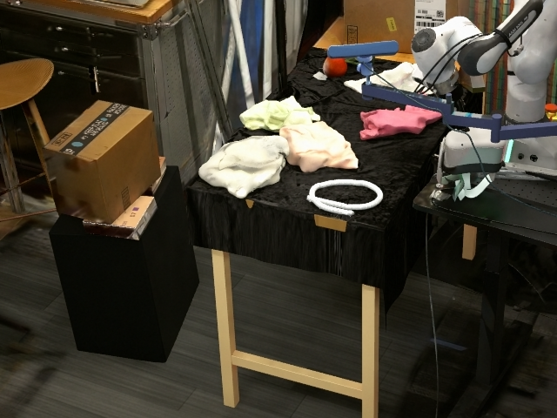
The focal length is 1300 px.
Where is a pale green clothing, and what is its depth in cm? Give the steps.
Location: (277, 116)
Endpoints: (241, 121), (312, 109)
Apparent span = sqrt((312 - 241)^2 + (121 - 109)^2) = 72 px
Actual span: about 22.5 cm
Depth = focal length * actual span / apparent span = 1300 * 22.5 / 72 = 406.2 cm
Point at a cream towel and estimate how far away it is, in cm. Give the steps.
Location: (250, 172)
Endpoints: (208, 183), (288, 145)
Apparent span = sqrt((288 - 208)^2 + (183 - 145)^2) = 89 px
Actual span: about 25.5 cm
Depth = focal length * actual span / apparent span = 1300 * 25.5 / 89 = 372.5 cm
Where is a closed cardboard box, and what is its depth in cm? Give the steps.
Location: (99, 164)
Endpoints: (55, 205), (153, 113)
Apparent span = sqrt((153 - 55)^2 + (205 - 113)^2) = 134 px
Actual span: about 44.1 cm
Depth = focal length * actual span / apparent span = 1300 * 44.1 / 134 = 427.8 cm
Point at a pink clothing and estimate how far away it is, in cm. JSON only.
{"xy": [416, 117], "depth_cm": 395.5}
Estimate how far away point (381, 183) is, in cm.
376.6
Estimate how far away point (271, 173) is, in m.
3.733
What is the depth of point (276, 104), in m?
4.061
